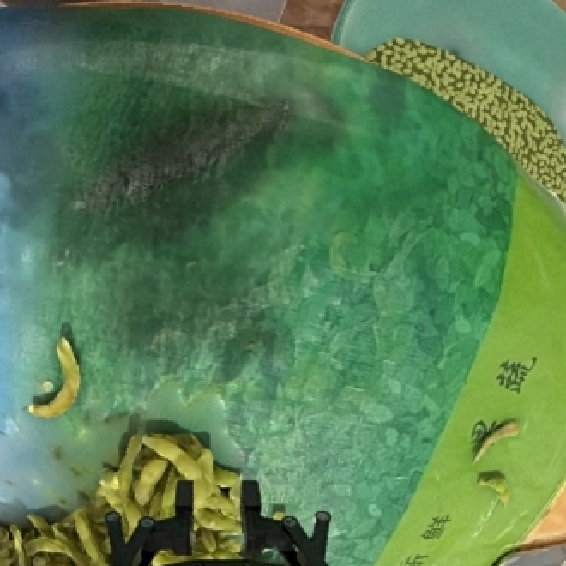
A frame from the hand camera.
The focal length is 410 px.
### Find the depth of the pod at <67, 367>. (Unit: mm)
201 mm

### What's farther from the viewpoint: the surface at <367, 119> or the teal plastic basin at <448, 16>?
the teal plastic basin at <448, 16>

### The pod at <67, 367> from the teal plastic basin at <448, 16>, distance in mm?
527 mm

### For this image, determine the depth of the surface at <283, 146>. (Unit: mm)
207 mm

### Quick one: the surface at <453, 192> or the surface at <102, 114>, which is farther out from the camera?
the surface at <453, 192>

### Can you tell how far the surface at <349, 479> is from the camera in mm?
252 mm

### The surface at <520, 81> — depth in mm?
458 mm

